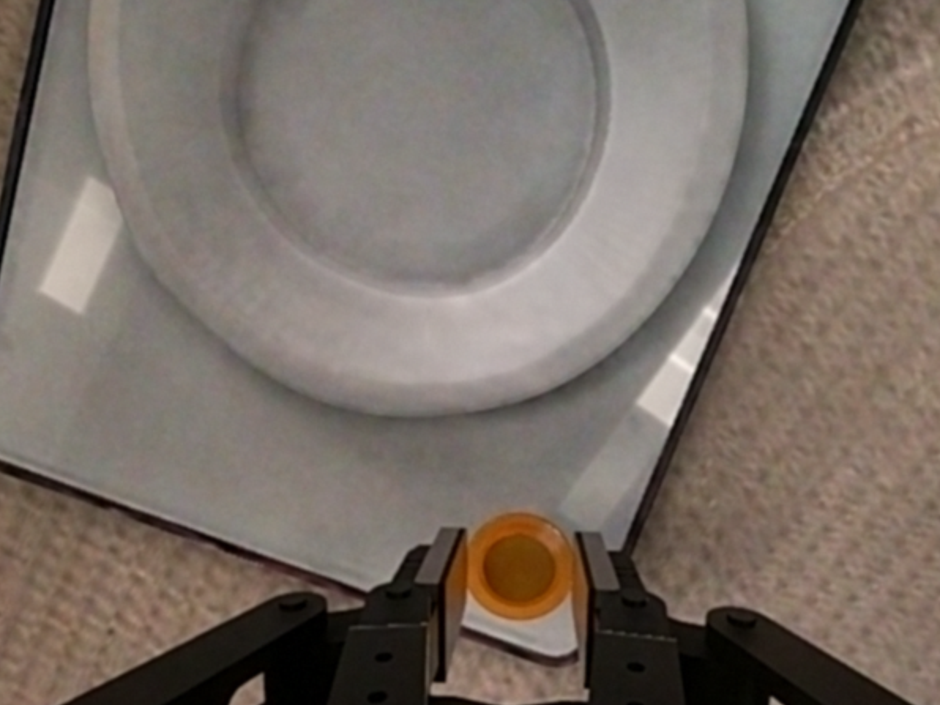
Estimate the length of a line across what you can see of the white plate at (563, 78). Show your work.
Real size ≈ 18.0 cm
Edges: (93, 111), (744, 111)
Size in the image = 744 - 93 = 651 px
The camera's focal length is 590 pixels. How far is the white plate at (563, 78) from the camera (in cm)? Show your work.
Distance from the camera = focal length × real size / size in the image = 590 × 18.0 / 651 = 16.3 cm
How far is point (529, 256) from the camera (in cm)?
18.1
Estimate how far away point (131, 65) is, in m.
0.166
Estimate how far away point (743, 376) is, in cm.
19.1
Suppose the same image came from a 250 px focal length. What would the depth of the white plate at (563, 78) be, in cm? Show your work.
Distance from the camera = focal length × real size / size in the image = 250 × 18.0 / 651 = 6.9 cm
